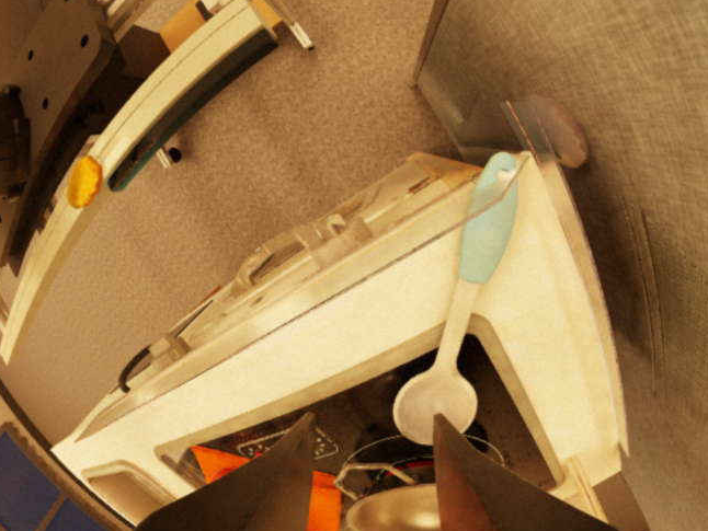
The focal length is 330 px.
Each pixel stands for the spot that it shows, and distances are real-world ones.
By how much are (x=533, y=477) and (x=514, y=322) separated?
13.9cm

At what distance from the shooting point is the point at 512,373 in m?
0.144

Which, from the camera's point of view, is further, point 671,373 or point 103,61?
point 671,373

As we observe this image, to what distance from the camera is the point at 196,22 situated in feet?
1.853

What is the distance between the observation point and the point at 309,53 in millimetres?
654

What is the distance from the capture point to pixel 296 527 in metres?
0.073

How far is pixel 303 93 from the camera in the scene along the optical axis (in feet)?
2.265

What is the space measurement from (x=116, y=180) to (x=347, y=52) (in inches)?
26.92

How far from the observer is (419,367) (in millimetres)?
147

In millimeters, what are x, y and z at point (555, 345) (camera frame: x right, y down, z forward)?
(100, 41, 141)

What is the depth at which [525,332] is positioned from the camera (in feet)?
0.458

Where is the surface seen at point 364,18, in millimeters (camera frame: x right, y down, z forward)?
(13, -566, 610)

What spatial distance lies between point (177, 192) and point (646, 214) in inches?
37.67

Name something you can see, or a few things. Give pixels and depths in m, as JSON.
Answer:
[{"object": "spoon", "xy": [411, 422], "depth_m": 0.143}, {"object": "wok", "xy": [391, 521], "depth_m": 0.183}]

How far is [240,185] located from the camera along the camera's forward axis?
784 mm

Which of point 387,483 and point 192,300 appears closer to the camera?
point 387,483

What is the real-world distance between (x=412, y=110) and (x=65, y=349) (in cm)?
178.1

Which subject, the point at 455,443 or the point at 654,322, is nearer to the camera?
the point at 455,443
